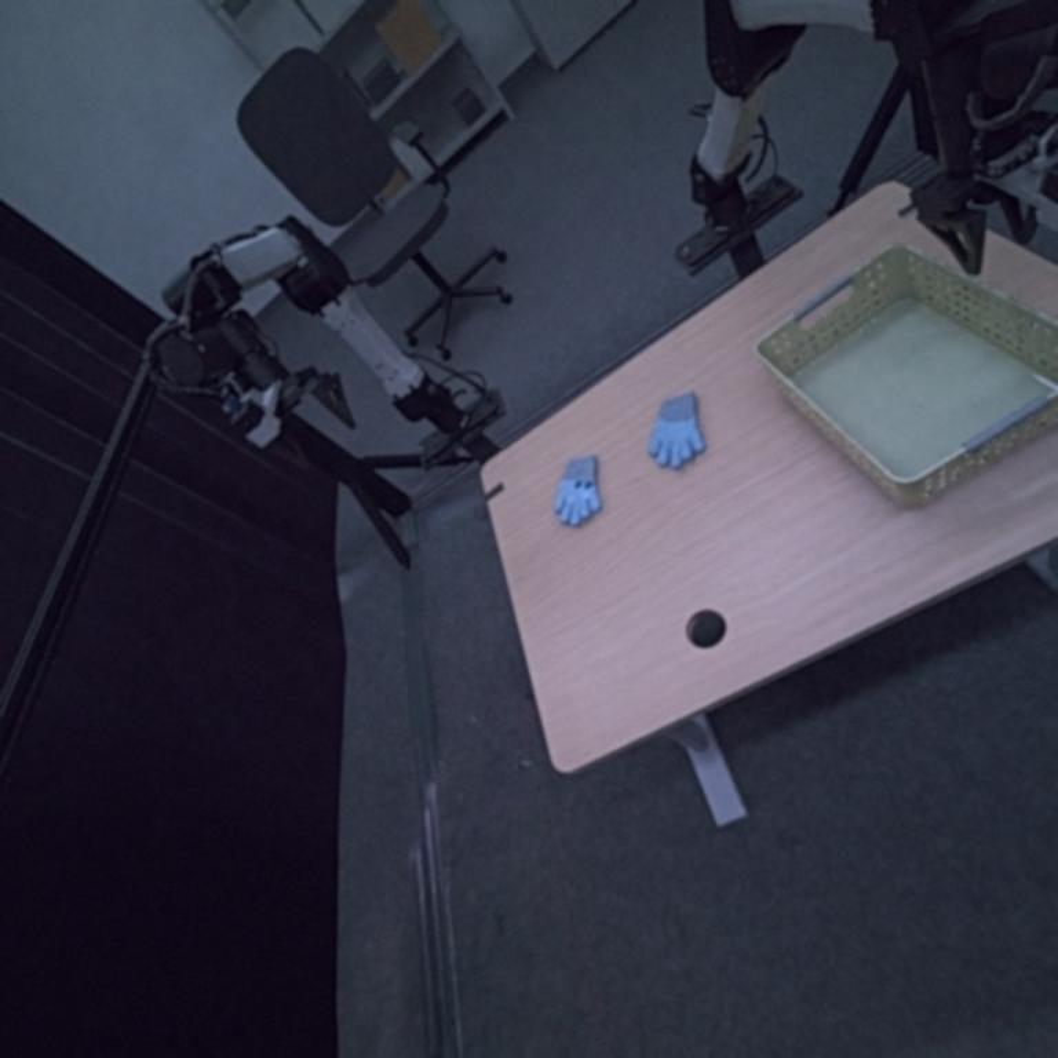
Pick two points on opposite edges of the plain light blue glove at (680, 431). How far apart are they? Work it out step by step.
Actual size ≈ 7.0 cm
Opposite edges: (651, 438), (698, 428)
Apparent size = √((698 − 651)² + (438 − 428)²) = 48 px
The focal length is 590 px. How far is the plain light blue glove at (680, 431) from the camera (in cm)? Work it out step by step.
Distance from the camera = focal length × actual size / apparent size = 590 × 7.0 / 48 = 86.0 cm
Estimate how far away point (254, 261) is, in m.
0.838
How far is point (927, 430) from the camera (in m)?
0.679
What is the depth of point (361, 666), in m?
2.030
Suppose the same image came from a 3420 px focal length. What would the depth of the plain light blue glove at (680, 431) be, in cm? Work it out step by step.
Distance from the camera = focal length × actual size / apparent size = 3420 × 7.0 / 48 = 498.8 cm
